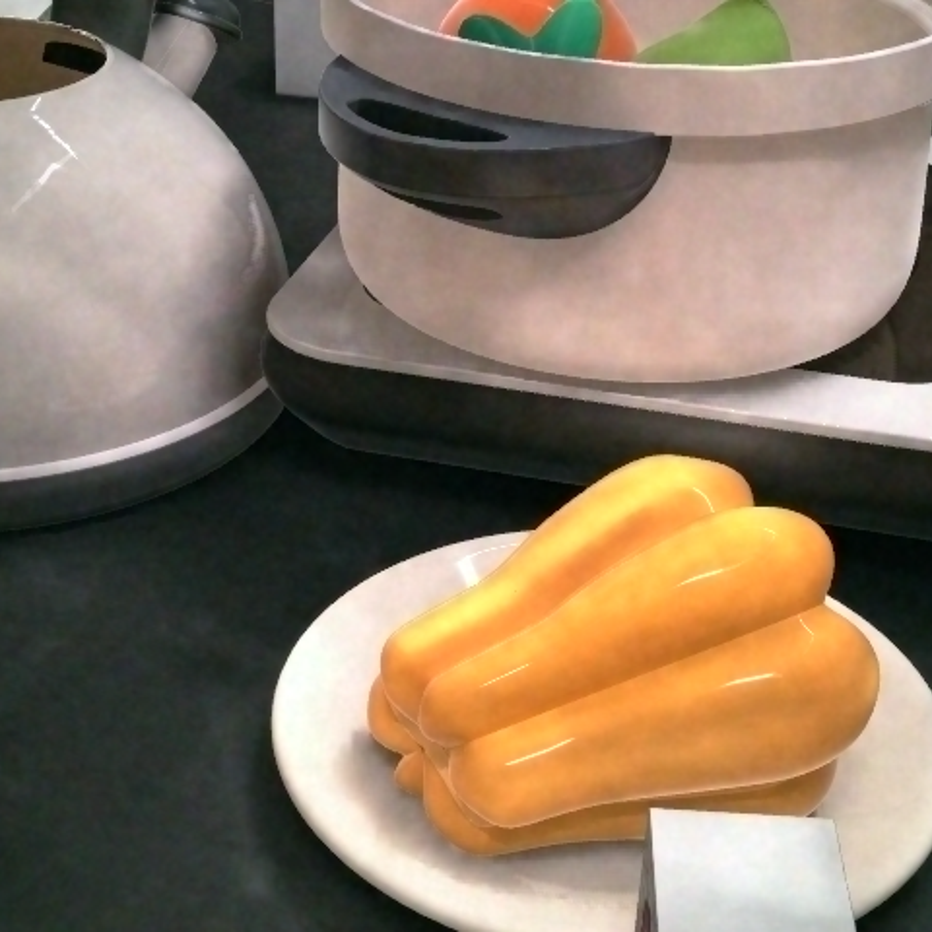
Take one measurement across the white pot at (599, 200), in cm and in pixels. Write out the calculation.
Real size ≈ 10.0 cm
Edges: (337, 191), (923, 191)
Apparent size = 923 - 337 = 586 px
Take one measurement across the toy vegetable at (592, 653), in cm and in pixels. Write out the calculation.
Real size ≈ 6.4 cm
Edges: (373, 683), (848, 620)
Apparent size = √((848 - 373)² + (683 - 620)²) = 479 px
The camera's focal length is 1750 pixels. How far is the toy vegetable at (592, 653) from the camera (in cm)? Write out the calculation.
Distance from the camera = focal length × real size / apparent size = 1750 × 6.4 / 479 = 23.4 cm
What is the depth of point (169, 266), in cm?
31.3
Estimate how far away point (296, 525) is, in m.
0.319
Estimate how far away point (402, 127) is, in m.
0.271
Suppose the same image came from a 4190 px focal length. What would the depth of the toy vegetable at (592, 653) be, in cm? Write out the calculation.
Distance from the camera = focal length × real size / apparent size = 4190 × 6.4 / 479 = 56.0 cm
